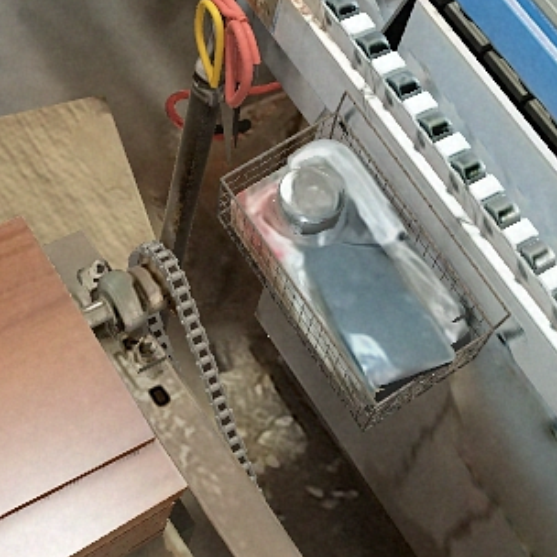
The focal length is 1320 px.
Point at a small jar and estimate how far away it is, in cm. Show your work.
Location: (301, 213)
Opposite edges: (275, 201), (344, 201)
Size in the image = 344 − 275 = 69 px
Actual size ≈ 6.2 cm
Distance from the camera = focal length × actual size ÷ size in the image = 1320 × 6.2 ÷ 69 = 118.6 cm
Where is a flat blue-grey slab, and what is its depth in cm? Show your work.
Location: (372, 288)
Opposite edges: (335, 334), (408, 284)
Size in the image = √((408 − 335)² + (334 − 284)²) = 88 px
Actual size ≈ 8.1 cm
Distance from the camera = focal length × actual size ÷ size in the image = 1320 × 8.1 ÷ 88 = 121.5 cm
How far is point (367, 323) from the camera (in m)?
1.137
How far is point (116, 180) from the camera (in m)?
1.784
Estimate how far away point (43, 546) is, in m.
0.968
